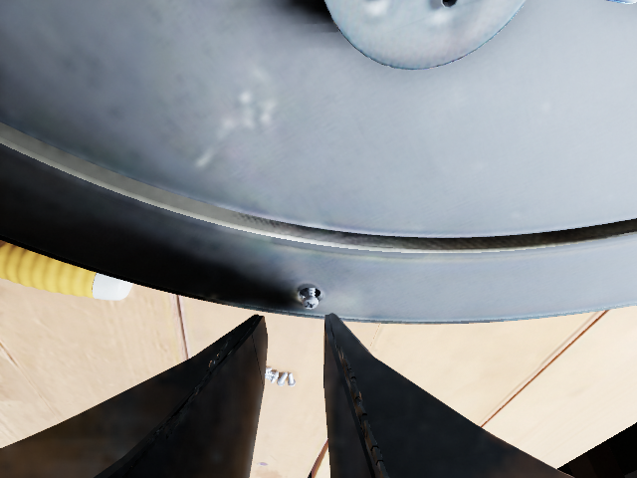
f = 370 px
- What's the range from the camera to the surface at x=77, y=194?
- 8.5 cm
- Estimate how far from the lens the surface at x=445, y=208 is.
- 8.6 cm
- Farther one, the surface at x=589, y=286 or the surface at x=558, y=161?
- the surface at x=589, y=286
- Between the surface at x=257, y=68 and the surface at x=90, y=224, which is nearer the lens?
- the surface at x=257, y=68
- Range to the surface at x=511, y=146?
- 7.5 cm
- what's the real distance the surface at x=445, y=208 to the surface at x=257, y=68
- 5.0 cm
